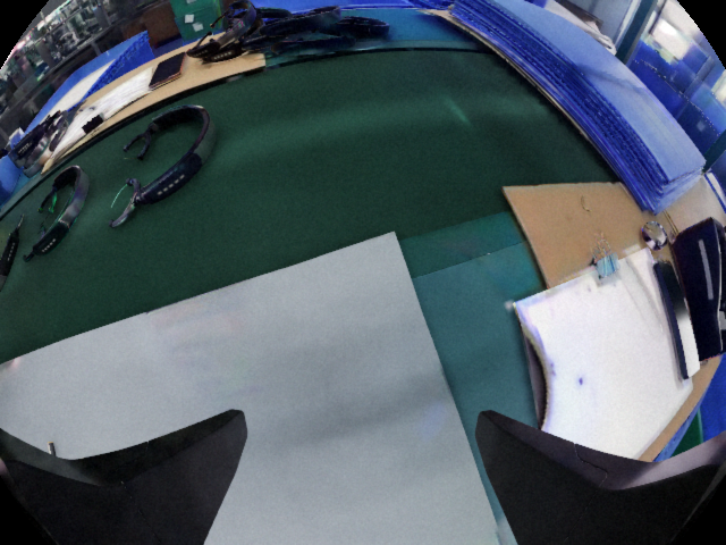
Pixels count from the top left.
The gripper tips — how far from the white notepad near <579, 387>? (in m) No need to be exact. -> 0.23 meters
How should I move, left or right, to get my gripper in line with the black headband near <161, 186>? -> Left
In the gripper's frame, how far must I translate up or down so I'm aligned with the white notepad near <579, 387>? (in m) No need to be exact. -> 0.06 meters down
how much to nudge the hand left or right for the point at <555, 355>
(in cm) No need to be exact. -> 17 centimeters right
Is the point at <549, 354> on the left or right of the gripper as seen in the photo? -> Right
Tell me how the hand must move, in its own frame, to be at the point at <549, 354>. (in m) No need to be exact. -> 0.16 meters right / 0.03 meters down / 0.13 meters forward
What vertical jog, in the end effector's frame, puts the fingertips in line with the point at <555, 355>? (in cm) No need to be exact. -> 3 centimeters down
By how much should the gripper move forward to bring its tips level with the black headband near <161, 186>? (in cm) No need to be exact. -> 20 centimeters
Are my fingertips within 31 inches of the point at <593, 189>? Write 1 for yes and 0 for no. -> 1
